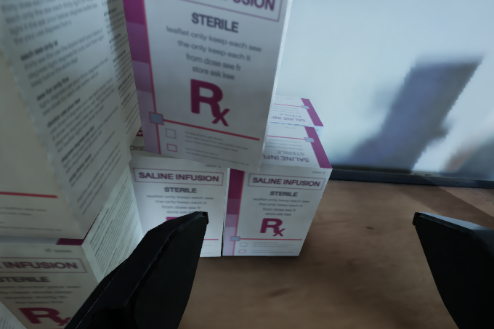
How far forward until the jaws are level with pixel (208, 115)? -> 6.1 centimetres
From the fingertips, how far forward (along the gripper axis) is pixel (378, 282)? -> 10.4 centimetres
Relative to my gripper, is pixel (195, 78) on the left or the right? -> Left
Along the line the hand is pointing, how far ahead of the fingertips does pixel (195, 78) lie? -> 5.7 centimetres
